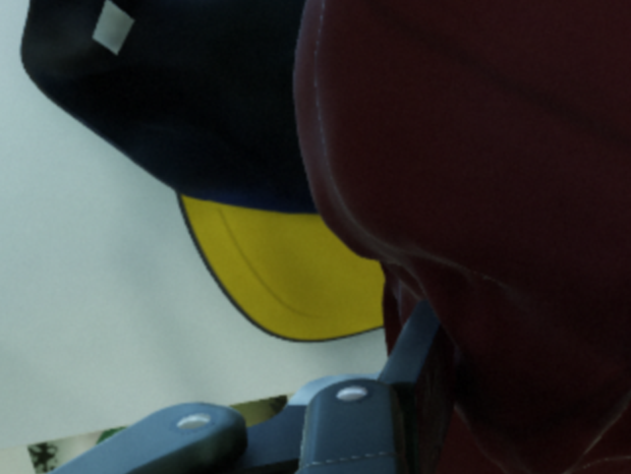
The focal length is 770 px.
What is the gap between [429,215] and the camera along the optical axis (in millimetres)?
111

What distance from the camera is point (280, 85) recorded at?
432 millimetres

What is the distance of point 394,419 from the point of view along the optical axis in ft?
0.336

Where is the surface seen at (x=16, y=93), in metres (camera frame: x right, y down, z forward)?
(-0.146, -0.078, 0.472)

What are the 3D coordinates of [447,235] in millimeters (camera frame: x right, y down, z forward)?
(19, 0, 110)

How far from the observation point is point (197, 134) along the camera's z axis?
43.2 centimetres

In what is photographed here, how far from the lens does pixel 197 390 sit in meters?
0.500

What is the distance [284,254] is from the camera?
43.3cm

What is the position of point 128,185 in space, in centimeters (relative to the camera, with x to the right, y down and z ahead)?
(-9.3, -3.0, 47.4)

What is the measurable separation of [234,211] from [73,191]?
10.4 centimetres

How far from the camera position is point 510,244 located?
10.2 cm

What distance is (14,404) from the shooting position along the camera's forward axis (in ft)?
1.717

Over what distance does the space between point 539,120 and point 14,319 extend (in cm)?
45.3

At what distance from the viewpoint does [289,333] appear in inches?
17.23

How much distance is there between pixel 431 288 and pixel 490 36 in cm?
4.5
